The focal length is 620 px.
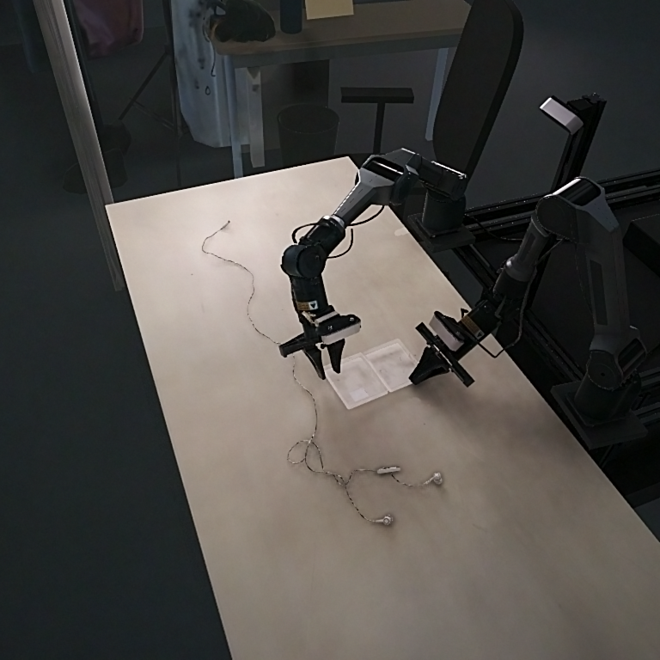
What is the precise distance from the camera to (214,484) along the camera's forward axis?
3.492ft

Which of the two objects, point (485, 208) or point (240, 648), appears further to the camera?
point (485, 208)

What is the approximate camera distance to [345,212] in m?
1.153

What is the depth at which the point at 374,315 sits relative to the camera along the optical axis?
1.365 m

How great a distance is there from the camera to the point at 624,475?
1681 mm

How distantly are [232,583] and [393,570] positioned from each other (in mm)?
248

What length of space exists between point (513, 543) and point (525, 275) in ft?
1.495

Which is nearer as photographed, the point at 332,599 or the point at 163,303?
the point at 332,599

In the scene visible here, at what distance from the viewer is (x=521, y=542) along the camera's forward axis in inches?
39.79

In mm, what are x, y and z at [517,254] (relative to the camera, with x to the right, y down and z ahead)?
(332, -133, 1102)

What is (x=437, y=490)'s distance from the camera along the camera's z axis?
1072 mm

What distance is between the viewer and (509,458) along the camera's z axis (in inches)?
44.15

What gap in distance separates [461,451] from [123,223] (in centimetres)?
99.7

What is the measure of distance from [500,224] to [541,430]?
62.8cm

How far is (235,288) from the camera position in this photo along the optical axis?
4.628ft

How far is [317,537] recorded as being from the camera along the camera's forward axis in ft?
3.295

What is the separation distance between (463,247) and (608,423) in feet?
1.972

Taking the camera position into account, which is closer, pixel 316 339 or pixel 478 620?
pixel 478 620

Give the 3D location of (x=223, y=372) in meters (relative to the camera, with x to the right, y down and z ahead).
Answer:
(-0.210, 0.084, 1.237)

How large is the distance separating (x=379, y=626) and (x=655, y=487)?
3.693 ft

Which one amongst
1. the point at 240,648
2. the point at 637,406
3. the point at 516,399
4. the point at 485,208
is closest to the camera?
the point at 240,648

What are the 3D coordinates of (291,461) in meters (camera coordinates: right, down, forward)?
(-0.068, 0.231, 1.102)

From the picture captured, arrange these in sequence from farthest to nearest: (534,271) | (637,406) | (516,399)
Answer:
1. (637,406)
2. (516,399)
3. (534,271)
